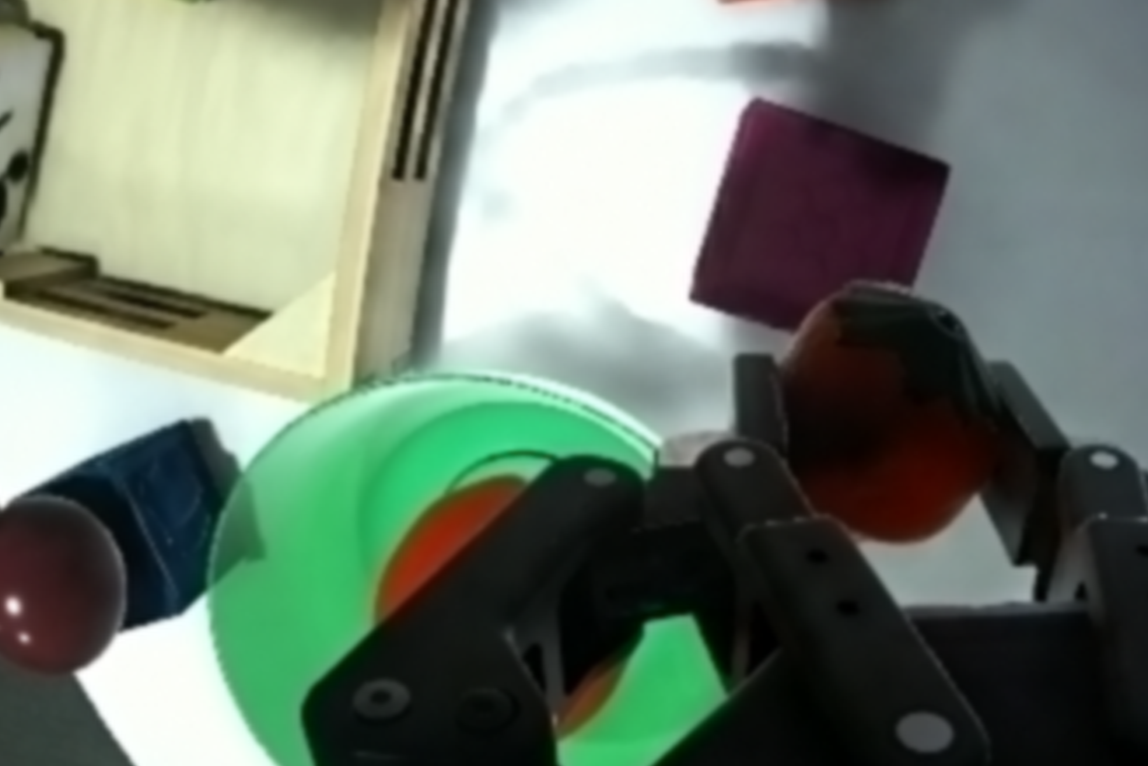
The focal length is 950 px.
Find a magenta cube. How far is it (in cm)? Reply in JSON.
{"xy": [782, 232], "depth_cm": 24.0}
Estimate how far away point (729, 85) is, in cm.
28.4
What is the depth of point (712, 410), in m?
0.302
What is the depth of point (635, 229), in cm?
29.2
